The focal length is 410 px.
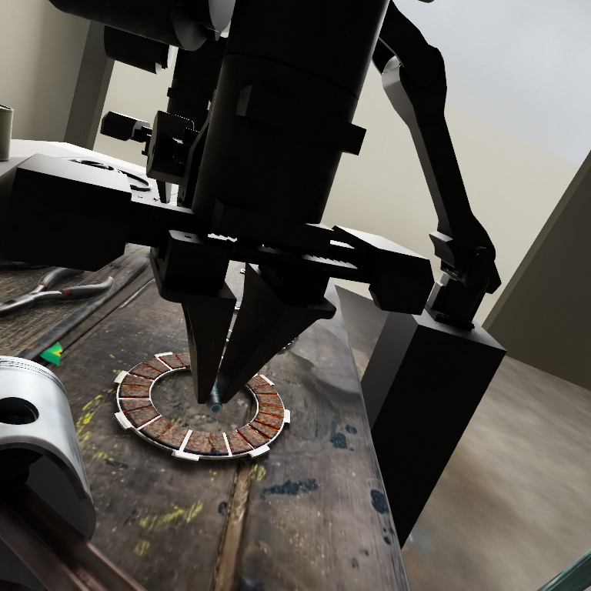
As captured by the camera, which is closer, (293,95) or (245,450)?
(293,95)

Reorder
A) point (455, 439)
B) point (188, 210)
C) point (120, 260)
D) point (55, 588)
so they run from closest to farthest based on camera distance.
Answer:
point (55, 588)
point (188, 210)
point (120, 260)
point (455, 439)

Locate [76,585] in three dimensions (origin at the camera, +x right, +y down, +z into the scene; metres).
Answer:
(-0.067, 0.089, 0.125)

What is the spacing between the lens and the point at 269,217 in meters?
0.157

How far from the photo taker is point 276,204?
6.15 inches

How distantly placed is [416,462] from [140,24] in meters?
0.684

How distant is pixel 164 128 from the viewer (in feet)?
0.663

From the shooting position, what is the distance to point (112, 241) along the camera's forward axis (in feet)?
0.446

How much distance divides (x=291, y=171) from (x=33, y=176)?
8.5 cm

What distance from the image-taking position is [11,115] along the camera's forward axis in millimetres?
712

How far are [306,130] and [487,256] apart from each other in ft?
1.665

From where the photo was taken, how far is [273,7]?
0.137 m

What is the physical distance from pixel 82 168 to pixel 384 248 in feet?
0.437

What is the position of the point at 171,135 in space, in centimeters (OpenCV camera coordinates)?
(-6.1, -8.0, 20.3)

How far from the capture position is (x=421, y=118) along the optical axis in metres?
0.519

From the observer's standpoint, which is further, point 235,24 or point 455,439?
point 455,439

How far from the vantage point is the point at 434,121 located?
526 mm
